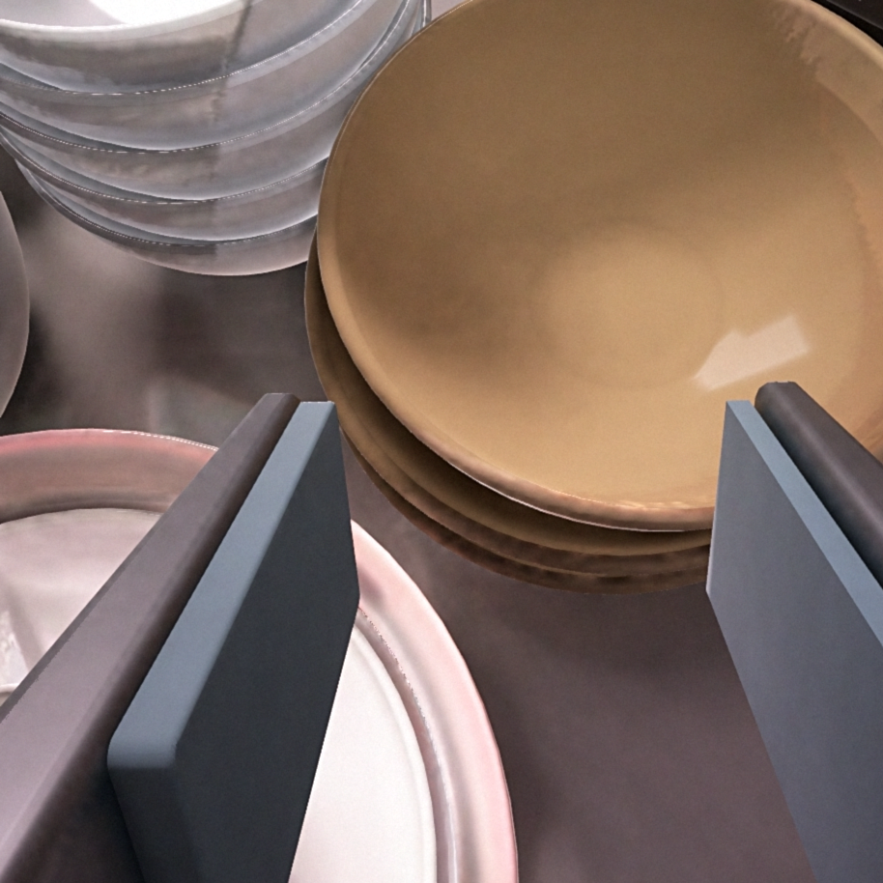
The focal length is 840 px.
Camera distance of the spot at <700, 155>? 20.5 centimeters
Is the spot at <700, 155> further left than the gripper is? No
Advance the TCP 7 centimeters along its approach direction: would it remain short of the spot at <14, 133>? Yes
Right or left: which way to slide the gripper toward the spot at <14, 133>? Left
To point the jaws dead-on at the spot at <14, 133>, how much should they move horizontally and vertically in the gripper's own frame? 10.7 centimeters left, 2.1 centimeters up
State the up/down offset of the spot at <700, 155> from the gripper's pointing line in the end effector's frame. 1.5 centimeters up
